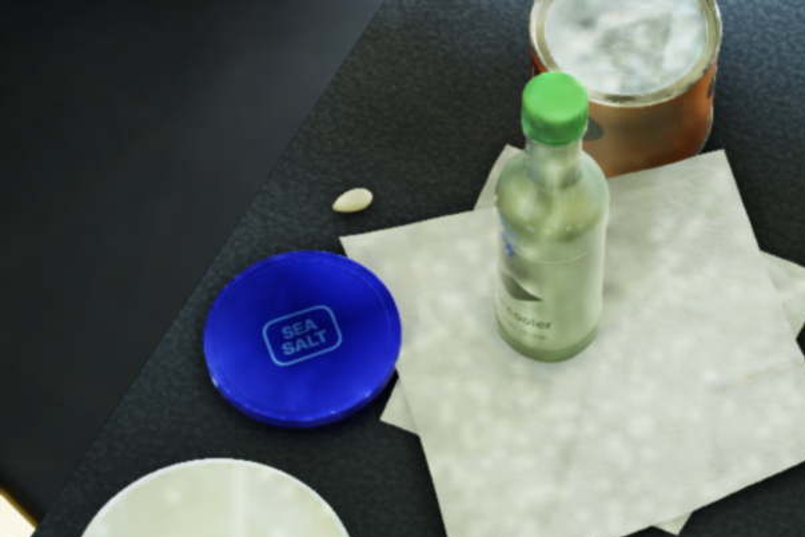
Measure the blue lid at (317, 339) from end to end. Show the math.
Physical size ≈ 8.7 cm
Endpoints: (202, 339), (401, 339)
Size in pixels = 401 − 202 = 199 px
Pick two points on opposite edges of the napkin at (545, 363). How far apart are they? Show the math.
Physical size ≈ 16.9 cm
Endpoints: (411, 411), (772, 284)
Size in pixels = √((772 − 411)² + (411 − 284)²) = 383 px
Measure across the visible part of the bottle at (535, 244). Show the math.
Physical size ≈ 4.5 cm
Endpoints: (496, 244), (604, 244)
Size in pixels = 604 − 496 = 108 px
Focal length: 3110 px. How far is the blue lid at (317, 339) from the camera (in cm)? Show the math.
Distance = focal length × physical size / size in pixels = 3110 × 8.7 / 199 = 136.0 cm
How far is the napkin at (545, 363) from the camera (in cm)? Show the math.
Distance = focal length × physical size / size in pixels = 3110 × 16.9 / 383 = 137.2 cm
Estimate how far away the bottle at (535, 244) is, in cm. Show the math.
Distance = focal length × physical size / size in pixels = 3110 × 4.5 / 108 = 129.6 cm
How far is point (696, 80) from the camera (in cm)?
135.4
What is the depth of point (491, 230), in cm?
138.0
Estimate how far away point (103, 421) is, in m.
1.660
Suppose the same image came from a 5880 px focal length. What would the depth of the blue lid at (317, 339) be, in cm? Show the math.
Distance = focal length × physical size / size in pixels = 5880 × 8.7 / 199 = 257.1 cm
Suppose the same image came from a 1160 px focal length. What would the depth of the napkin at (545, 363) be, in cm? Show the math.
Distance = focal length × physical size / size in pixels = 1160 × 16.9 / 383 = 51.2 cm
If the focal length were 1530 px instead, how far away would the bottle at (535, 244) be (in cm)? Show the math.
Distance = focal length × physical size / size in pixels = 1530 × 4.5 / 108 = 63.8 cm
